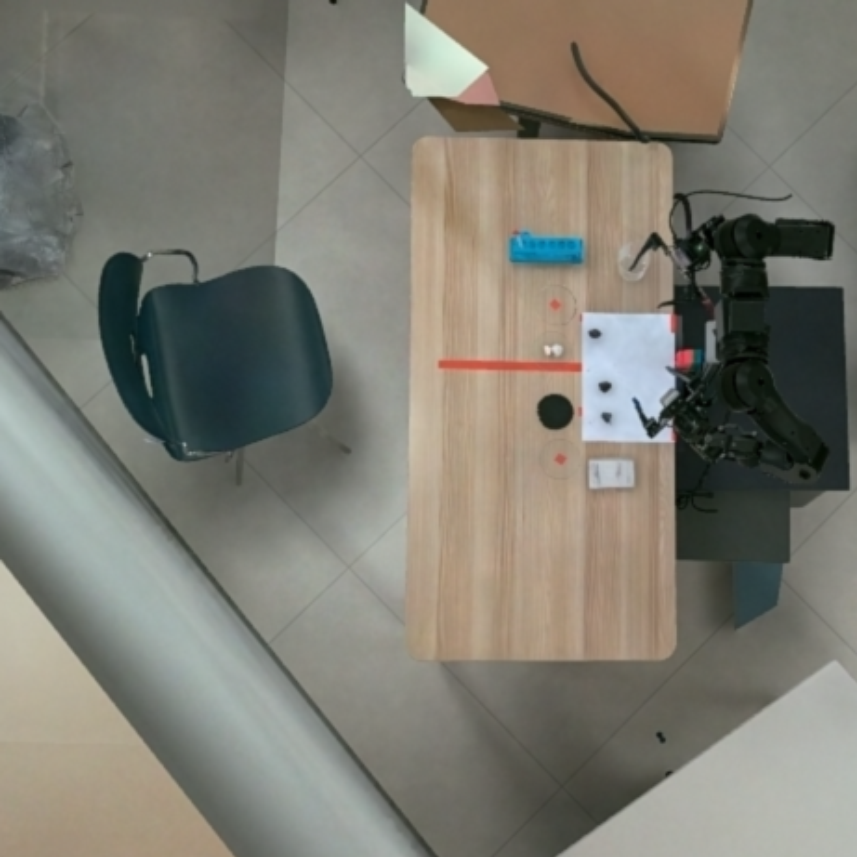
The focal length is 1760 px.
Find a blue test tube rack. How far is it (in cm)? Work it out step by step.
Pixel: (540, 248)
Opposite edges: (509, 246), (583, 248)
Size in pixels = √((583 − 509)² + (248 − 246)²) = 74 px
Actual size ≈ 17.0 cm
Depth = focal length × actual size ÷ size in pixels = 1760 × 17.0 ÷ 74 = 404.3 cm
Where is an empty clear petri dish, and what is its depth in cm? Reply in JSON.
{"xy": [556, 454], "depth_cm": 396.0}
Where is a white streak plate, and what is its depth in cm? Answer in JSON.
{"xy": [621, 476], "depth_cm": 395.4}
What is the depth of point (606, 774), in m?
4.587
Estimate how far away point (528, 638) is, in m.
3.887
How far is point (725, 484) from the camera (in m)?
4.200
